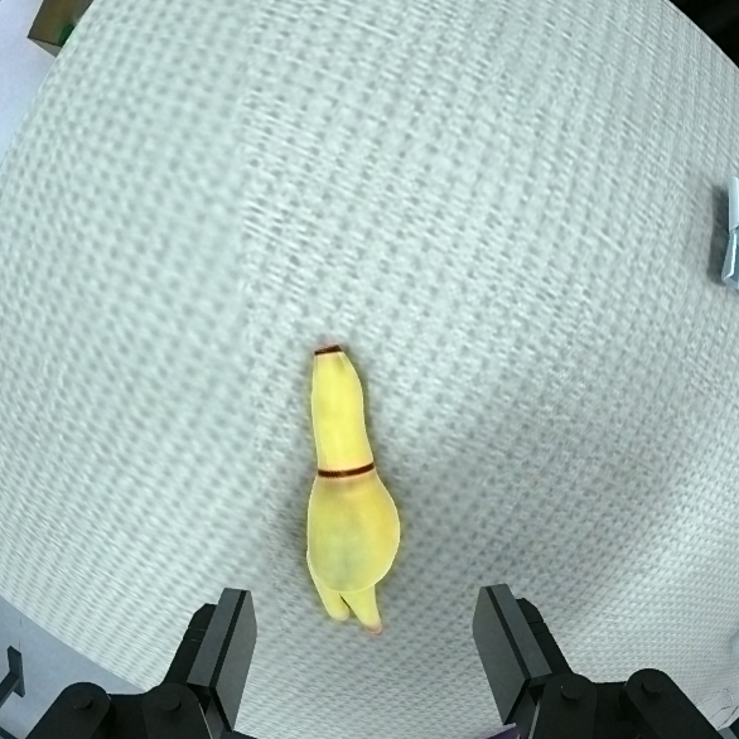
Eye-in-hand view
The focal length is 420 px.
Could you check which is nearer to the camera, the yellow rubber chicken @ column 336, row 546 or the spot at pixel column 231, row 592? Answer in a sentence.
The spot at pixel column 231, row 592 is nearer the lens.
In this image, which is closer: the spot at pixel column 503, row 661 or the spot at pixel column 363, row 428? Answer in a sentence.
The spot at pixel column 503, row 661 is in front.
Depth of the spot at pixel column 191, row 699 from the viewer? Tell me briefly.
Roughly 2.4 inches.
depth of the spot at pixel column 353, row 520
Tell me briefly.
Depth: 6.2 inches.
